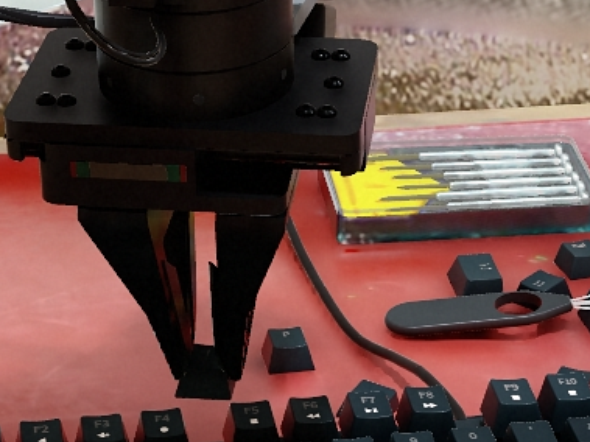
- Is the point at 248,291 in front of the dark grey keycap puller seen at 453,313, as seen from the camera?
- Yes
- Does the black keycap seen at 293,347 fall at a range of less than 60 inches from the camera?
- Yes
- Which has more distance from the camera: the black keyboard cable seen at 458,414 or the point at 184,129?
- The farther one is the black keyboard cable seen at 458,414.
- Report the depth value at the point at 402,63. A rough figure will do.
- I'd estimate 40 inches.
